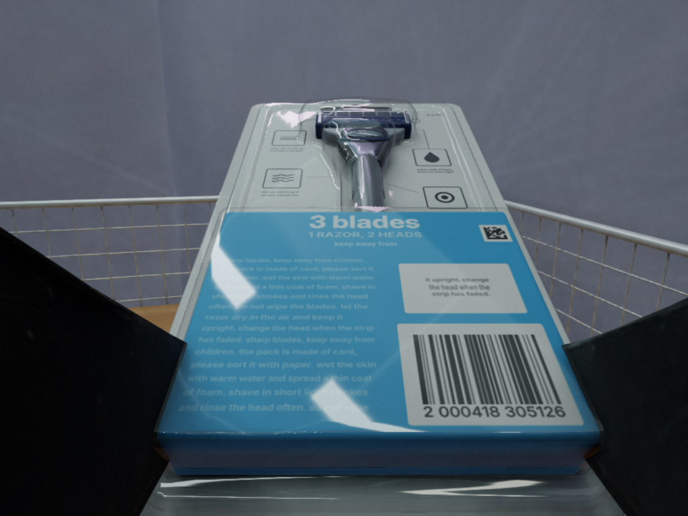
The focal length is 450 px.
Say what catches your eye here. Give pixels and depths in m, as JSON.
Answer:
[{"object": "white wire shelf", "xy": [673, 249], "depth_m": 0.170}]

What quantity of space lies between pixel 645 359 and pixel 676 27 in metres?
0.242

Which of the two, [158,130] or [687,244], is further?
[158,130]

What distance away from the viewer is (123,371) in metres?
0.067

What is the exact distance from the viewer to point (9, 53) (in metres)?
0.572

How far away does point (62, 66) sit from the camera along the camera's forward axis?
611 millimetres

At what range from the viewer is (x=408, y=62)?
35.6 centimetres

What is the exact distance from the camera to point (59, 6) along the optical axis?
594 mm

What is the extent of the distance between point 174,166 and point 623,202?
0.645m

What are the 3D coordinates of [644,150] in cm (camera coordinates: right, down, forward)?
(16.5, -5.9, 25.0)

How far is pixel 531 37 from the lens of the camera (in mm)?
283

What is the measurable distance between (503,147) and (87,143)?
59.3cm

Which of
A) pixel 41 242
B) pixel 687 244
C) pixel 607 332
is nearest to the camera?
pixel 607 332

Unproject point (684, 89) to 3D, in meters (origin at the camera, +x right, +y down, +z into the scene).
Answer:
(0.174, -0.086, 0.232)

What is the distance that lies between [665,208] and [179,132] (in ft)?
2.080

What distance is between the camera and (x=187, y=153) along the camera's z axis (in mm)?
681

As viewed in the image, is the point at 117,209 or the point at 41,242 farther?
the point at 117,209

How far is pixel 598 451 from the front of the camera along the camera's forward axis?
0.260 feet
